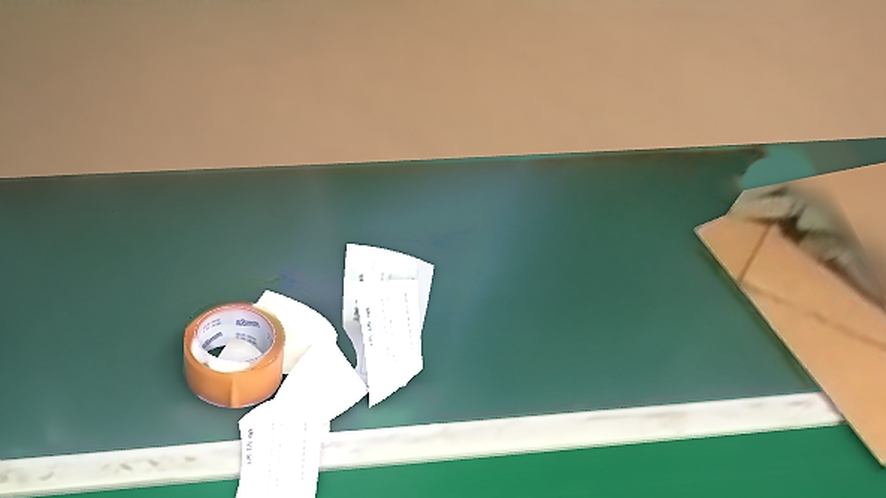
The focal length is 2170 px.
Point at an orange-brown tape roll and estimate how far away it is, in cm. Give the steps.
Location: (239, 391)
Edges: (231, 408), (236, 300)
Apparent size = sqrt((236 - 231)^2 + (408 - 300)^2) = 108 px
Actual size: about 11.5 cm
Depth = focal length * actual size / apparent size = 2170 * 11.5 / 108 = 231.1 cm
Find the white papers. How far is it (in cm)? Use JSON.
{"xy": [329, 380], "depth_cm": 227.6}
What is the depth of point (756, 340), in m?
2.439
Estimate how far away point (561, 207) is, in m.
2.545
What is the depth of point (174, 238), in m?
2.409
